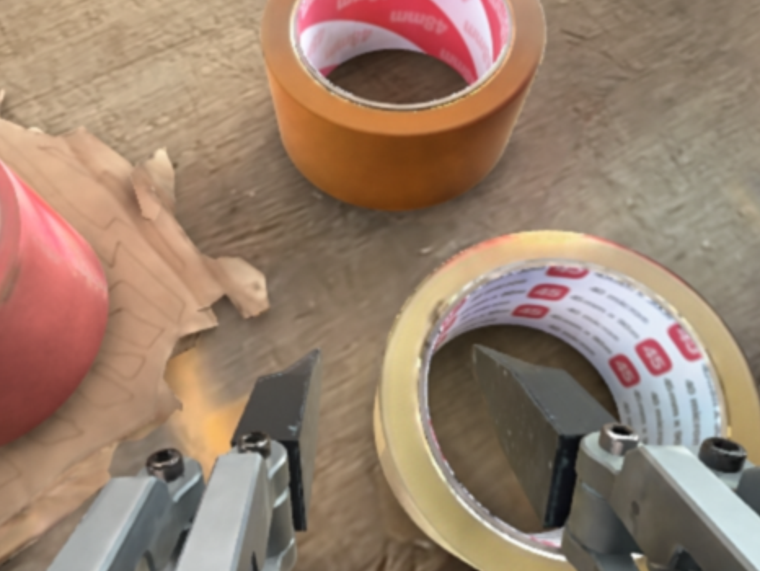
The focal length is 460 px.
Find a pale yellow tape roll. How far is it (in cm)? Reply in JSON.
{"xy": [676, 330], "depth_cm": 12.7}
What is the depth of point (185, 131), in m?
0.208
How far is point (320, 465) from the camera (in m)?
0.162
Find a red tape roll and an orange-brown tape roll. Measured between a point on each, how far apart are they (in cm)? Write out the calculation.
Red tape roll: pixel (30, 261), depth: about 13.3 cm
Orange-brown tape roll: pixel (503, 54), depth: about 16.1 cm
Offset across the image: about 16.7 cm
Depth offset = 16.1 - 13.3 = 2.8 cm
Distance = sqrt(offset across the image^2 + depth offset^2) = sqrt(16.7^2 + 2.8^2) = 16.9 cm
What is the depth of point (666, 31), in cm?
21.7
